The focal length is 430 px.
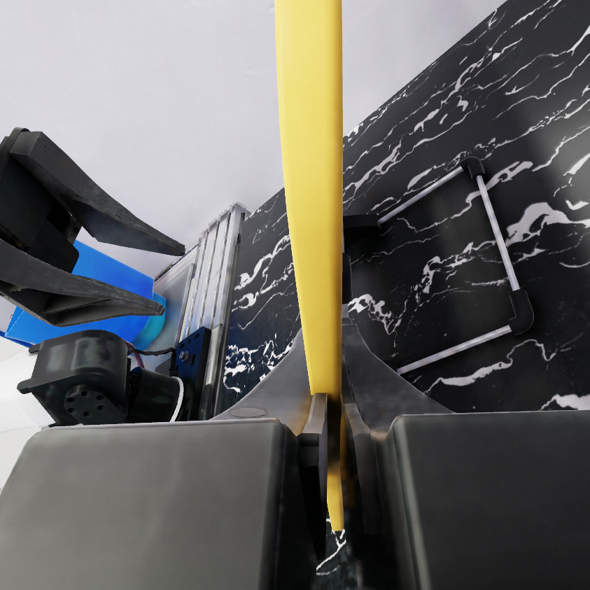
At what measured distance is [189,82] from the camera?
0.536m

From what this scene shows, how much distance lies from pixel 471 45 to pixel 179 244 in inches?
12.97

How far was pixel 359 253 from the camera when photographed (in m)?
0.398

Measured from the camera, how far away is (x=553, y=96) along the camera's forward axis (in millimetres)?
299

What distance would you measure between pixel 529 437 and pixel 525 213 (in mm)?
289

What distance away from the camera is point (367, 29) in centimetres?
46.6

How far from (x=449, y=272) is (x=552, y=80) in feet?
0.544

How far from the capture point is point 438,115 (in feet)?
1.291

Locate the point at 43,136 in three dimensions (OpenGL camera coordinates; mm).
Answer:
(-155, 99, -295)

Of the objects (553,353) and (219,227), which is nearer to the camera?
(553,353)

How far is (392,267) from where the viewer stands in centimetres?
35.6

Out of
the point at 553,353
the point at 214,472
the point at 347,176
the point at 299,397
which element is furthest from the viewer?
the point at 347,176

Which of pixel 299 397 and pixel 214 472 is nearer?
pixel 214 472

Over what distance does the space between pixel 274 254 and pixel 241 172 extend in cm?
17.9

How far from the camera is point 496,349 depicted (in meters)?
0.254

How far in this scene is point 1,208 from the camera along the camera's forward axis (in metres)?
0.290

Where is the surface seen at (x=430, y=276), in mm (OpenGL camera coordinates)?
(104, 14, -320)
